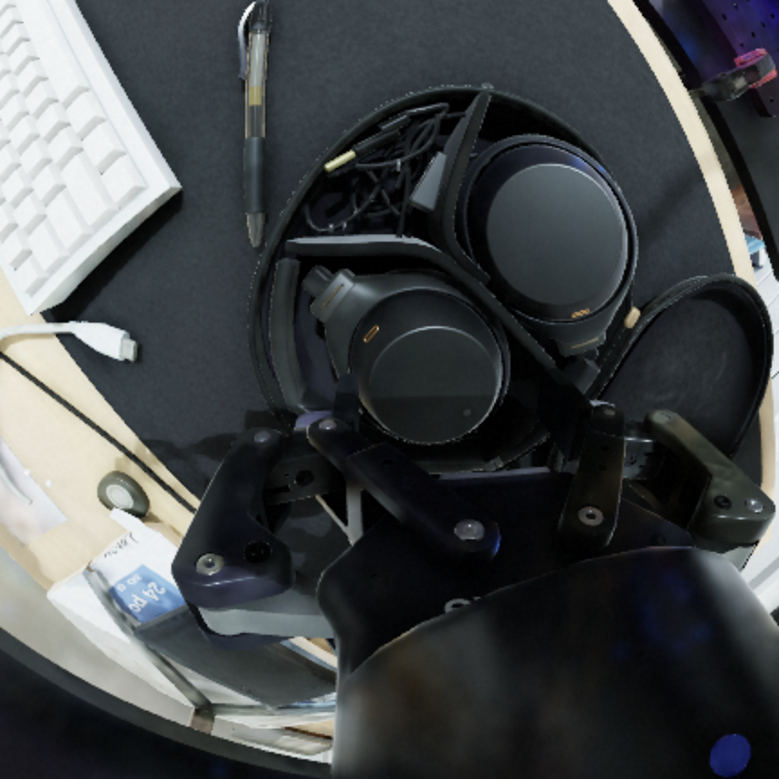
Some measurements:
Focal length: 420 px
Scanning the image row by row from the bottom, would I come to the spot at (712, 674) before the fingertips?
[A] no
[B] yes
[B] yes
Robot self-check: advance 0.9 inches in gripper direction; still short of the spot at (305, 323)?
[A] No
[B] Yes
[B] Yes
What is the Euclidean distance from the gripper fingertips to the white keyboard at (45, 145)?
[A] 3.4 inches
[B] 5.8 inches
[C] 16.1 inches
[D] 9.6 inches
[D] 9.6 inches
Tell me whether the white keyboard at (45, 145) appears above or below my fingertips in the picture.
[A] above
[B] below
[A] above
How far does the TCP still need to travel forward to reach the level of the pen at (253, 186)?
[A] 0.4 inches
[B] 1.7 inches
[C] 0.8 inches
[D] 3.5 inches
[B] 1.7 inches
